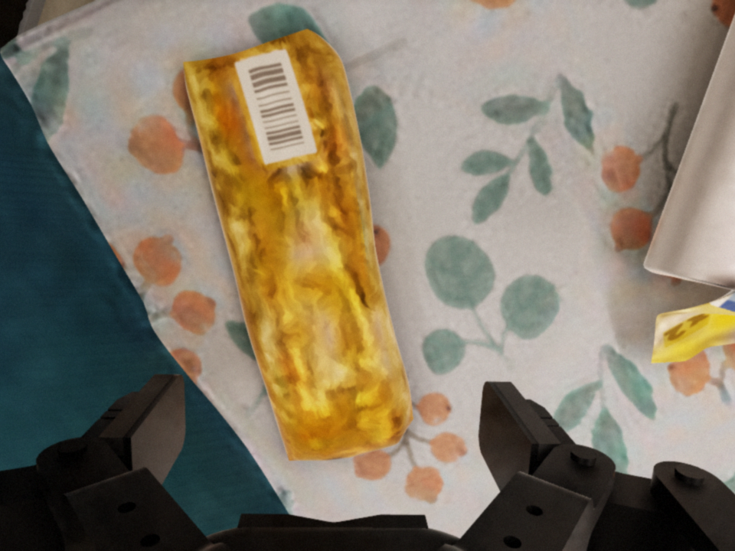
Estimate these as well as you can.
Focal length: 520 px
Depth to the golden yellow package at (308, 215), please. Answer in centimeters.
21.0 centimetres.
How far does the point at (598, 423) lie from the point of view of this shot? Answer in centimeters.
26.7 centimetres.
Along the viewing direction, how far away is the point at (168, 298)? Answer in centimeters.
24.3 centimetres.
